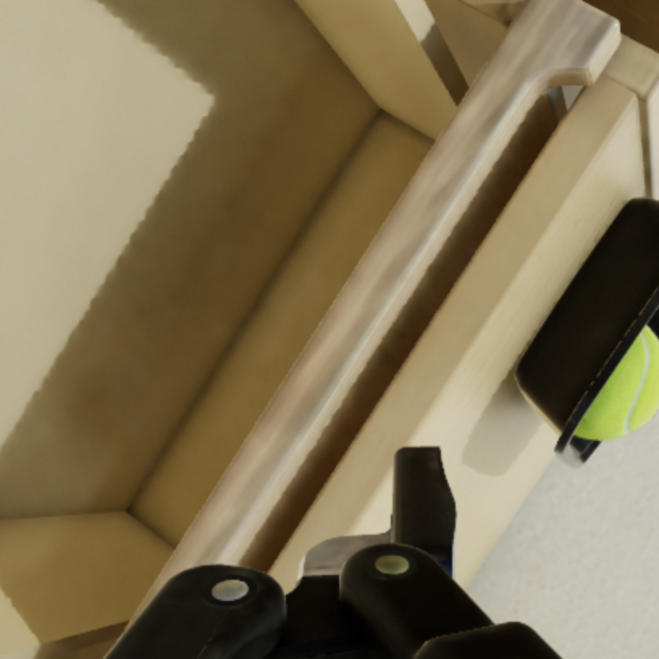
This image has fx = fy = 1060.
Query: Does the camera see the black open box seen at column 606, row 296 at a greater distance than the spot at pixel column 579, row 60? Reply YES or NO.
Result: YES
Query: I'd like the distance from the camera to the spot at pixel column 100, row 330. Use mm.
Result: 543mm
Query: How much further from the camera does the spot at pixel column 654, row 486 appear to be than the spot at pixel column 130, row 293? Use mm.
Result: 354mm
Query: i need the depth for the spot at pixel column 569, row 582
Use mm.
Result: 911mm
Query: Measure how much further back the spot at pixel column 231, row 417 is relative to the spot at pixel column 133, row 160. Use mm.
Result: 188mm
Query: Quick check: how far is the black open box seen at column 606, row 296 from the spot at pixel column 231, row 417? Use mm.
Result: 272mm
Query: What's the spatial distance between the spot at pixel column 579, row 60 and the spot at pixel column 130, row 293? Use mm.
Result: 255mm
